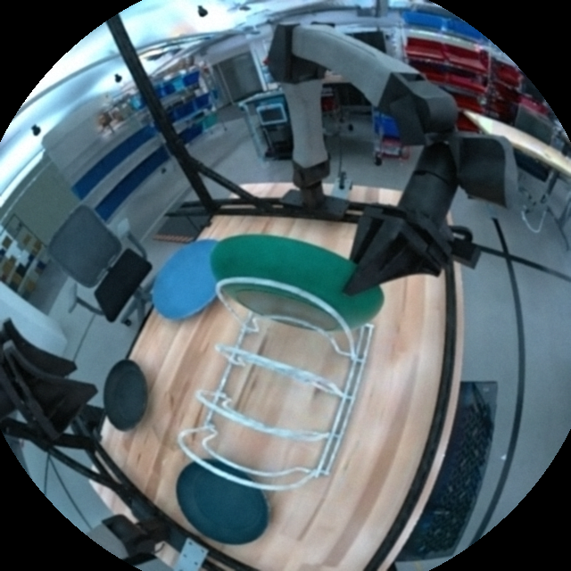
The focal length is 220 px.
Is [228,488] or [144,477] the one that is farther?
[144,477]

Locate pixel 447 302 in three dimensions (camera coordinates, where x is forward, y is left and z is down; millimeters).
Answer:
(370, -335, 36)

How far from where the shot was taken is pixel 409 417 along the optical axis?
28.8 cm

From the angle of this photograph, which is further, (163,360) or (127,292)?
(127,292)

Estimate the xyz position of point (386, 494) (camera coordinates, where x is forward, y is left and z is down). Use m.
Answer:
(0.221, -0.170, 0.350)

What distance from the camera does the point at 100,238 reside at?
121.9 cm

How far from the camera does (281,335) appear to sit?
0.43 m

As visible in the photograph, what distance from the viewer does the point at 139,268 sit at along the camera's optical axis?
1.23 m

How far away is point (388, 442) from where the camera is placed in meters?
0.28

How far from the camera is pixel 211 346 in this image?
1.491 feet

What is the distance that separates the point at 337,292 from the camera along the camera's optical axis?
206 mm

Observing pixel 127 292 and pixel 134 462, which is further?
pixel 127 292

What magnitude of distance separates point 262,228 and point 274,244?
17.53 inches

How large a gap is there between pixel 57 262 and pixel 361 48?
1905 mm

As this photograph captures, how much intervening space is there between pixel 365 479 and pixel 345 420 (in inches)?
4.71

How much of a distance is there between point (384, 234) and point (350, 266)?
44 millimetres

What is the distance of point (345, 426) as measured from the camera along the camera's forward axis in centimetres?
31.1
